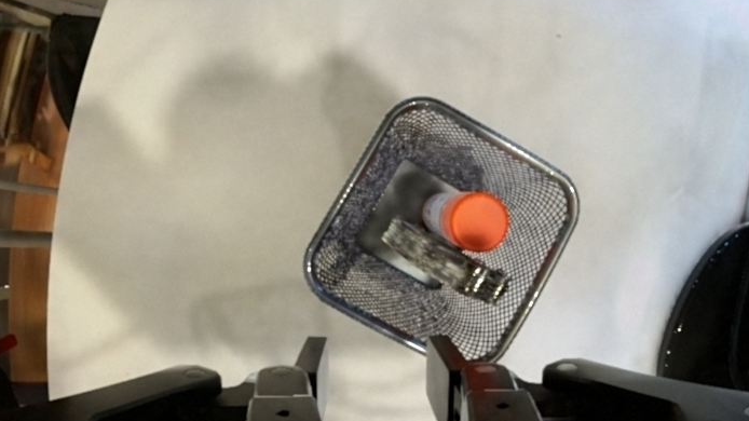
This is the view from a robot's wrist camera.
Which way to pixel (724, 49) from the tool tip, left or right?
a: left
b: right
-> b
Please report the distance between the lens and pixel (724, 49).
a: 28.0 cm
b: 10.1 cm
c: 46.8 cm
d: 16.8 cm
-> a
